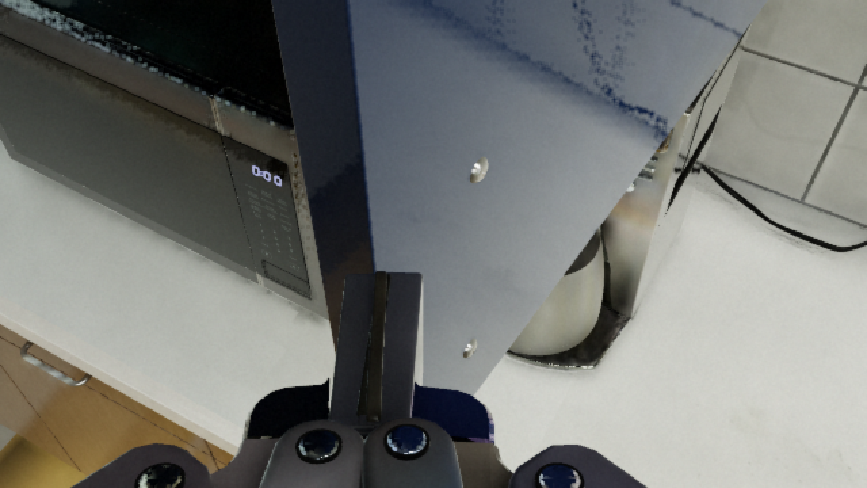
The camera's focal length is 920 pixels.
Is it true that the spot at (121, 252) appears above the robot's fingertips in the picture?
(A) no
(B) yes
(B) yes
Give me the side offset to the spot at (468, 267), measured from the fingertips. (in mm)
20 millimetres to the right
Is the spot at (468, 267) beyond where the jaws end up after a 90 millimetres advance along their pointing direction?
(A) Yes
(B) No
(A) Yes
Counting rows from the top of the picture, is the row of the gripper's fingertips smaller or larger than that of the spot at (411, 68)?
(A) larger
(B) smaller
(A) larger
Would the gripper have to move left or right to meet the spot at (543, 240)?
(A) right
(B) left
(A) right
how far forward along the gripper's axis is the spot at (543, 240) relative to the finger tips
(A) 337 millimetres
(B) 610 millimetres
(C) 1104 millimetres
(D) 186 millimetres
(D) 186 millimetres
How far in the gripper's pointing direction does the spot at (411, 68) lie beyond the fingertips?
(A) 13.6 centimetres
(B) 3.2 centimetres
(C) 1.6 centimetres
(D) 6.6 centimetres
(D) 6.6 centimetres
